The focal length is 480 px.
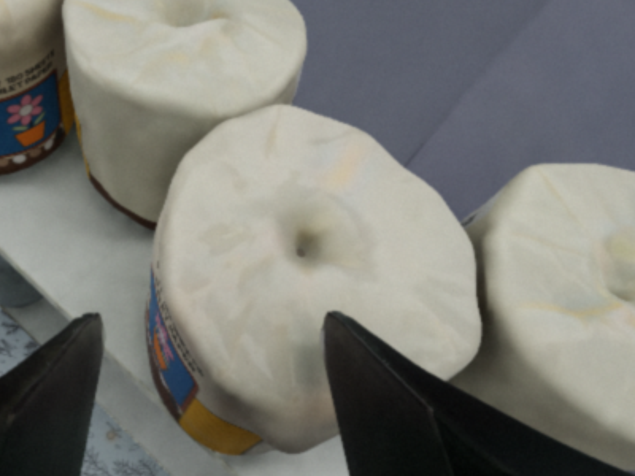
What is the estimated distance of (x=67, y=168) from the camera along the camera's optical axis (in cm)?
26.6

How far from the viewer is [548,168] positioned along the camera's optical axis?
22.1 cm

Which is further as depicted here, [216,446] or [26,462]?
[216,446]

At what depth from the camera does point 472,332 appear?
16.7 centimetres

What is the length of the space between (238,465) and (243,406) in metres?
0.11

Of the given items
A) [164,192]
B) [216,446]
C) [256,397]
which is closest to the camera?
[256,397]

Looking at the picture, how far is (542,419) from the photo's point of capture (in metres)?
0.19

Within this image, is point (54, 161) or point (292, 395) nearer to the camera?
point (292, 395)

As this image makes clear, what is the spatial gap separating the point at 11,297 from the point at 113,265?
0.29 meters

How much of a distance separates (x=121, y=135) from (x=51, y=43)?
0.215 ft

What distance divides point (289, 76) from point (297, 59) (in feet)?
0.04

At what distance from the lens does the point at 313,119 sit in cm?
19.0

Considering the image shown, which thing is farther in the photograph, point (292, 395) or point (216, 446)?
point (216, 446)

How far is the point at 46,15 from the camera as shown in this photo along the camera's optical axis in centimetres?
18.5

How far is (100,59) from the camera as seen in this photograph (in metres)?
0.17

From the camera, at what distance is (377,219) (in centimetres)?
17.6

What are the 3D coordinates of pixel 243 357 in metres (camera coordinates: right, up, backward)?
(-0.022, -0.034, -0.139)

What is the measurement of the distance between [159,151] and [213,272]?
7.8 centimetres

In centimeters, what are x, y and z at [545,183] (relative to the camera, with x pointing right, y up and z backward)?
(8.6, 2.3, -21.7)

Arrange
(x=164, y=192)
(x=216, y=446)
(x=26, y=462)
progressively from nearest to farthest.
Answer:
(x=26, y=462)
(x=216, y=446)
(x=164, y=192)

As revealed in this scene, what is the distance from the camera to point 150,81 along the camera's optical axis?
6.85 inches

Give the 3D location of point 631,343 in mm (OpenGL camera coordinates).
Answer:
(96, -32, -186)

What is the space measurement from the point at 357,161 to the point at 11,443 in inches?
5.83
